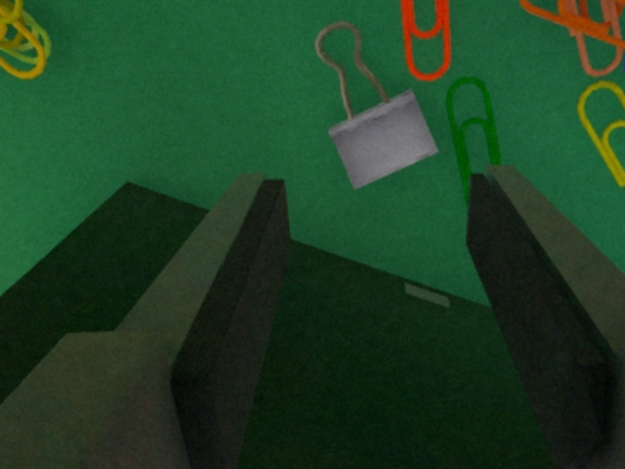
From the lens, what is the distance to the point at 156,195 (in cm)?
10.6

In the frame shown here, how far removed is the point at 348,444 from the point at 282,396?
0.011 metres

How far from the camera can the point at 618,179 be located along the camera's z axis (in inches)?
3.79

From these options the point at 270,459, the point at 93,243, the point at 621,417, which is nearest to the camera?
the point at 621,417

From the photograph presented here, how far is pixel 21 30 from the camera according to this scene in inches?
3.51

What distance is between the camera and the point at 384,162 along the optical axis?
0.093 m

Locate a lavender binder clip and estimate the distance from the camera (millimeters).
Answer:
(358, 141), 94 millimeters

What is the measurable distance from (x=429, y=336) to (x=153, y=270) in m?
0.049

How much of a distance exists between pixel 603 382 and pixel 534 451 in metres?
0.045

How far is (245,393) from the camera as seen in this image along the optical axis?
0.169 feet

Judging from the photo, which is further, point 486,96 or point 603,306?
point 486,96

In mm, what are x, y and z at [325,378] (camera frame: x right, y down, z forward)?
(2, 21, 76)

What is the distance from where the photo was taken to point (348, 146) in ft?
0.309

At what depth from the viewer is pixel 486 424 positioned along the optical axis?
7.7 cm

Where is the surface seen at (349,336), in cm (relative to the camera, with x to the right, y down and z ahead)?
(0.6, 1.7, 8.6)

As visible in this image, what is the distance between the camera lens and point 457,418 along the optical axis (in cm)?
7.7

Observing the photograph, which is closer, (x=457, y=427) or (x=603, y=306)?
(x=603, y=306)

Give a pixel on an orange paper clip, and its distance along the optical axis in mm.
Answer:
(574, 24), 82 mm

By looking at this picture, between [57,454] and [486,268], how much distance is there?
2.14 inches
